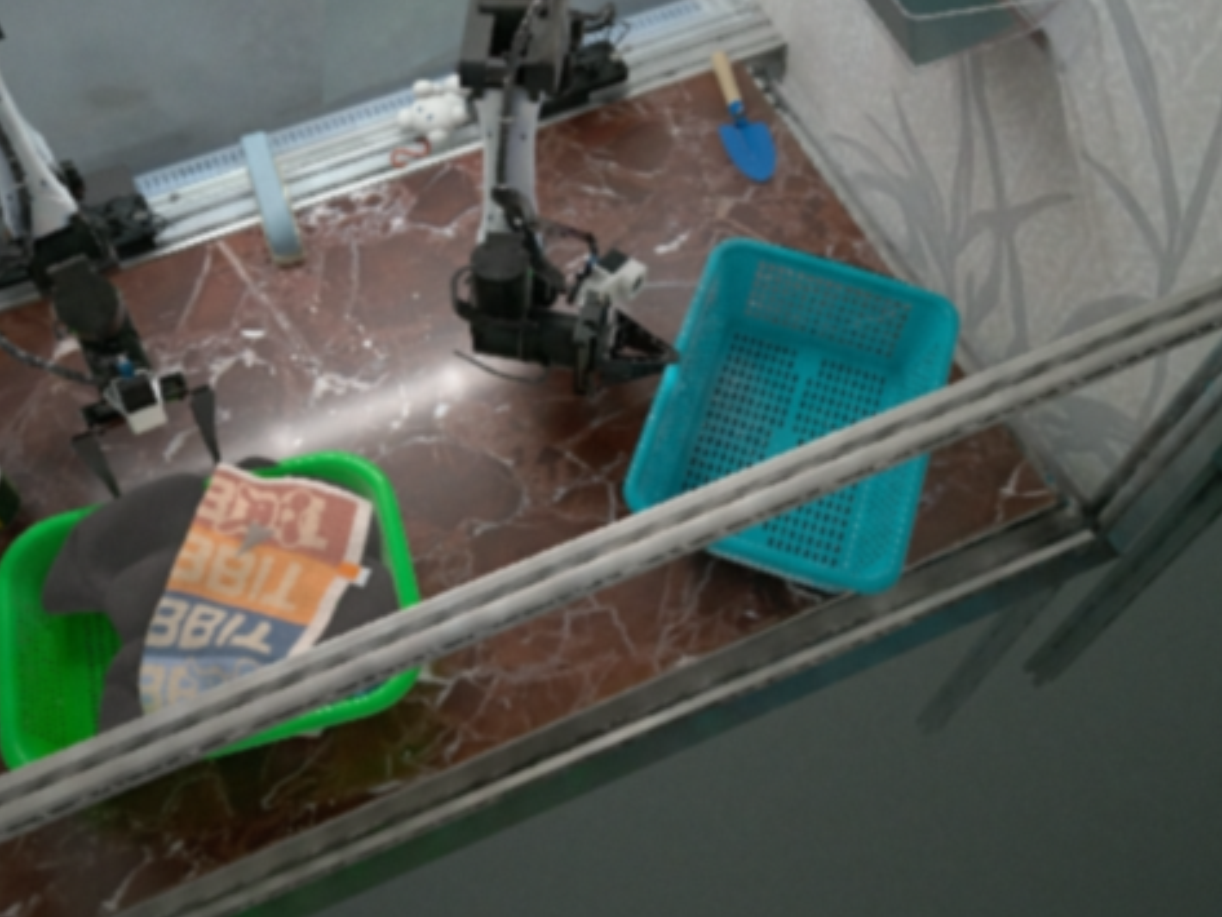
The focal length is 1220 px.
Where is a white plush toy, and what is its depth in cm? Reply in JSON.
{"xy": [437, 120], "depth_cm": 149.2}
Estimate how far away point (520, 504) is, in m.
1.262
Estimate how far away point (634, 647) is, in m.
1.181
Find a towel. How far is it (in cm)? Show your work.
Position in the image: (264, 603)
Opposite edges: (170, 572), (320, 632)
Span in pixels = √((320 - 170)² + (632 - 572)²) = 162 px
Actual span ≈ 14.7 cm
Depth = focal length × actual span / span in pixels = 1220 × 14.7 / 162 = 110.7 cm
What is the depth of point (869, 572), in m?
1.148
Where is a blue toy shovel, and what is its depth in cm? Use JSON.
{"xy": [755, 138], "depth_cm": 150.1}
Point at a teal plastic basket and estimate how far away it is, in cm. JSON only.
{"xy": [915, 337], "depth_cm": 128.6}
